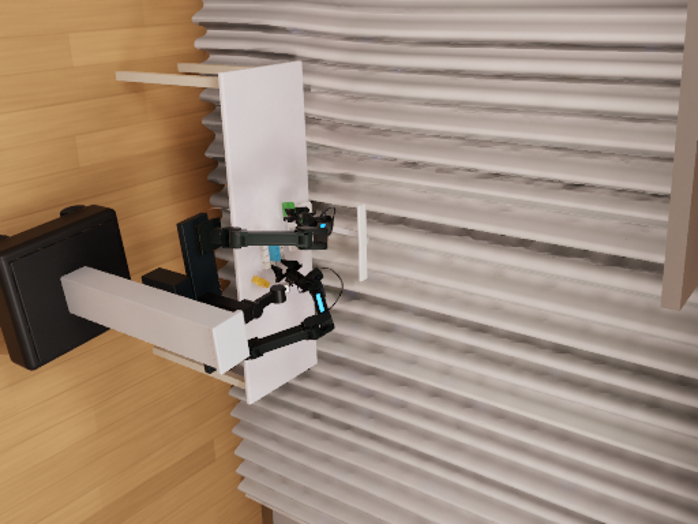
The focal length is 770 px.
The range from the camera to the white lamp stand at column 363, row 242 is 3.32 m.
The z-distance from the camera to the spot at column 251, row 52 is 3.67 m.
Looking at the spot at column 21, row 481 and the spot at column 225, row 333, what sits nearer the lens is the spot at column 225, row 333.
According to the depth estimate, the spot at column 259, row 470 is 4.64 m from the camera.
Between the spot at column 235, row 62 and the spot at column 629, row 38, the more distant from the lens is the spot at column 235, row 62.
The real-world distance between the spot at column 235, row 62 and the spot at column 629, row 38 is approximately 1.95 m.
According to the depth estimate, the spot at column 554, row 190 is 2.94 m from the camera.
